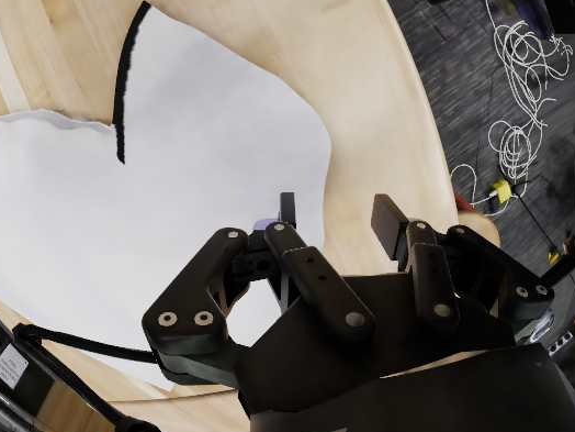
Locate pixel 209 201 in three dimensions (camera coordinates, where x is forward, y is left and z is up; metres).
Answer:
(0.188, 0.051, 0.009)

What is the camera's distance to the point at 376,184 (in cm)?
19.3

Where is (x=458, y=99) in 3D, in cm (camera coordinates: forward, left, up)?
(110.2, -78.3, 50.8)

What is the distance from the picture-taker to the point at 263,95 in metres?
0.16

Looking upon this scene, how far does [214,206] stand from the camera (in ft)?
0.62

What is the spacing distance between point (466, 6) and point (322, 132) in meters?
1.38

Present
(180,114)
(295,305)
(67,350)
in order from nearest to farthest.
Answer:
(295,305) → (180,114) → (67,350)

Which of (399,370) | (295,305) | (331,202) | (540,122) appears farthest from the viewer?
(540,122)

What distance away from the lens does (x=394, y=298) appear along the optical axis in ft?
0.28

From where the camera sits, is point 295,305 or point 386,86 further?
point 386,86

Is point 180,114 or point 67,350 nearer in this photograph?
point 180,114

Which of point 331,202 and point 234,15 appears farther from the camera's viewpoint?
point 331,202

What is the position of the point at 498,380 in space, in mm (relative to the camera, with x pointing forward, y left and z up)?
(30, -30, -25)

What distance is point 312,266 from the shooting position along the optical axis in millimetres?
89

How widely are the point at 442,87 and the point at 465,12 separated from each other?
391 mm

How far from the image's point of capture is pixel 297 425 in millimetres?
40

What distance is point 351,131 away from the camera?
0.577 feet

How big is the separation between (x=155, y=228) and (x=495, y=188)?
1.56 m

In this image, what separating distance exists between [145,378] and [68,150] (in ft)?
0.92

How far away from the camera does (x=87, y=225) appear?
194 mm

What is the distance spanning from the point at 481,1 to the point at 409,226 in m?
1.50

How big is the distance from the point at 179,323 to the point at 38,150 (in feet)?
0.66

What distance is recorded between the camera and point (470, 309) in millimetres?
78
